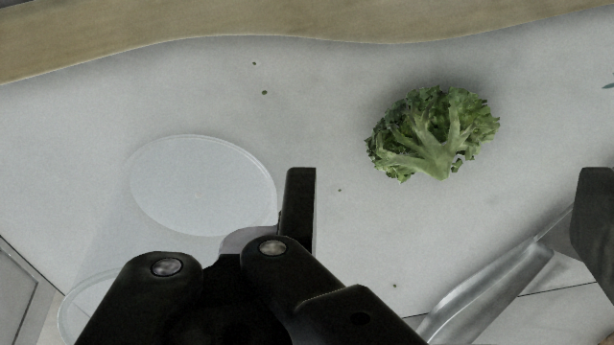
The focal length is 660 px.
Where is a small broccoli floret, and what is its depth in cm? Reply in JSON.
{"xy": [444, 120], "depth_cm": 20.5}
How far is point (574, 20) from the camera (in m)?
0.198
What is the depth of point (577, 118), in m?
0.223
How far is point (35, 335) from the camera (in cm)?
150.1
